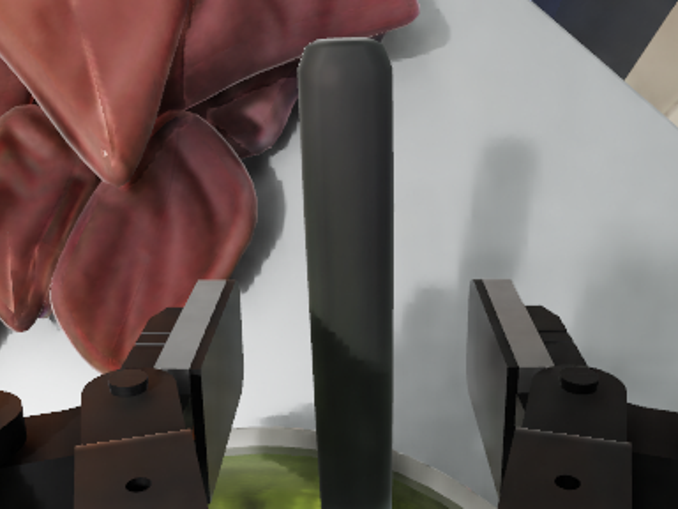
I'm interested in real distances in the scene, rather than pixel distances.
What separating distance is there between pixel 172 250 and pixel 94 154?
0.033m

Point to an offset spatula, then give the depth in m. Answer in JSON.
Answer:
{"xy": [338, 250], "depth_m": 0.164}

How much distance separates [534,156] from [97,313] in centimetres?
14.3

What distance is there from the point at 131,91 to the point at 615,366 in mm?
162

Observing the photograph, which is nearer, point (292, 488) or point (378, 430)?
point (378, 430)

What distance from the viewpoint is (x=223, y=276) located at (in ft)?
0.843

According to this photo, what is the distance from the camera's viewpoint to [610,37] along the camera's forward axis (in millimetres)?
619

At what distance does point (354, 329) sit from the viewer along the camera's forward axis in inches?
6.67

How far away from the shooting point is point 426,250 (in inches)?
10.85

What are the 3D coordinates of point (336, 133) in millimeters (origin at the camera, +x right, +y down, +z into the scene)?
(0, -22, 157)

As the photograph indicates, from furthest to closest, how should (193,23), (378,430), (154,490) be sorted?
(193,23), (378,430), (154,490)

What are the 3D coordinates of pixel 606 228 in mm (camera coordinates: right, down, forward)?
(84, -8, 276)

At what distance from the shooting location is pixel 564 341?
0.138m

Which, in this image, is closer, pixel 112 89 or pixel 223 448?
pixel 223 448

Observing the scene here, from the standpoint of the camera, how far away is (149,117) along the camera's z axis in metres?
0.242

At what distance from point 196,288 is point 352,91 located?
4.4 cm

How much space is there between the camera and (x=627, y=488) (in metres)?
0.084

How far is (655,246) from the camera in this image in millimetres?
274
